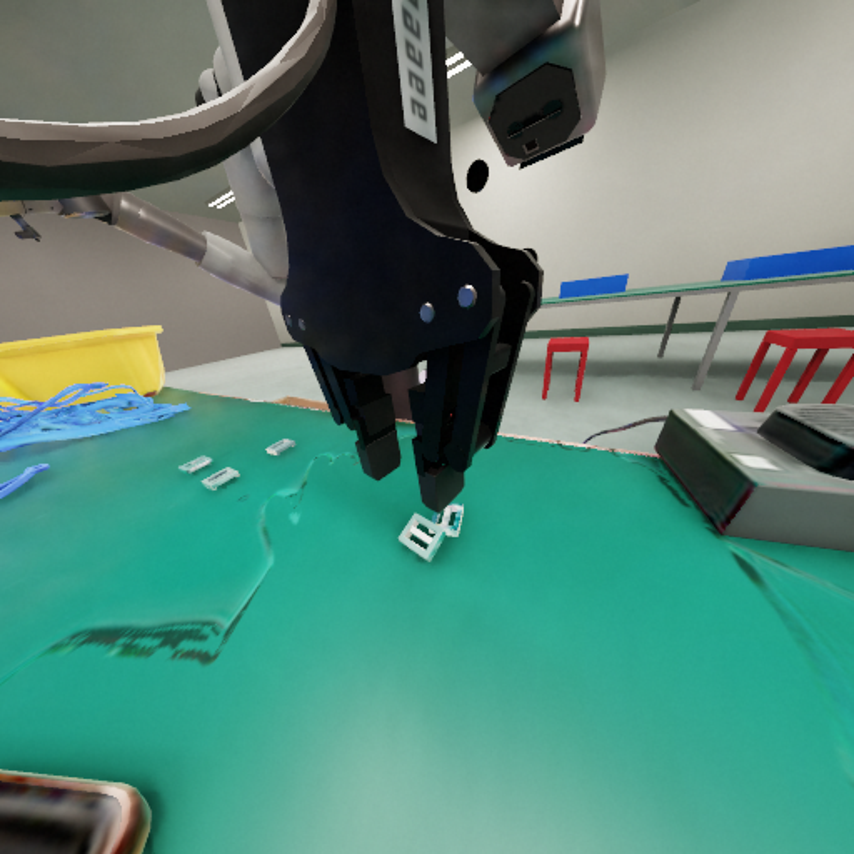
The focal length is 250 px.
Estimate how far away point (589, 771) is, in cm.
6.3
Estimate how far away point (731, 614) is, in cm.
8.9
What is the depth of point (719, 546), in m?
0.111
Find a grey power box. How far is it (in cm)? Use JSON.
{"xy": [741, 469], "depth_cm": 10.8}
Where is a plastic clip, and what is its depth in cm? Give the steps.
Pixel: (441, 536)
Edge pixels: (406, 525), (438, 546)
Span in the image = sqrt((438 - 406)^2 + (546 - 525)^2) = 38 px
True span: about 2.0 cm
Distance from the camera = focal length * true span / span in the image = 250 * 2.0 / 38 = 13.2 cm
